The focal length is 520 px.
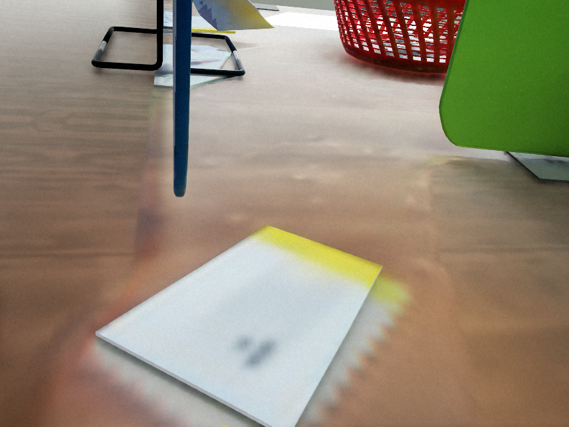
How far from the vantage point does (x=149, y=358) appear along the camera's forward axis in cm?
12.5

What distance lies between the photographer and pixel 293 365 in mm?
129

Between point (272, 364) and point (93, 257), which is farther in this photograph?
point (93, 257)

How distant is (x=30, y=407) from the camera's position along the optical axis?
112 millimetres

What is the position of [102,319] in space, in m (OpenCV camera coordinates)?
(-0.048, 0.028, 0.138)

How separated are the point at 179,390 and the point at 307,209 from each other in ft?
0.33

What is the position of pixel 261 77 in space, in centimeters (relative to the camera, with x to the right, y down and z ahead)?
(-1.7, -9.9, 38.2)

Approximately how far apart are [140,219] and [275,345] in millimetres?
78

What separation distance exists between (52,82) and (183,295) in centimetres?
22.6

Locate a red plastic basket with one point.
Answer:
(411, 65)

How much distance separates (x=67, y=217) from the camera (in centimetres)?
18.1

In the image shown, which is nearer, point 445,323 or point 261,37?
point 445,323

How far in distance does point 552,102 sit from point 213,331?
22.2 centimetres

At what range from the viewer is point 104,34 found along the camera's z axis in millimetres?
452

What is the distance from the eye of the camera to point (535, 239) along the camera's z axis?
0.21 m

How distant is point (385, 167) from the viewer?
0.839 feet

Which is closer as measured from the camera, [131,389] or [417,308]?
[131,389]

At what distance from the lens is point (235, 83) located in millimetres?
359
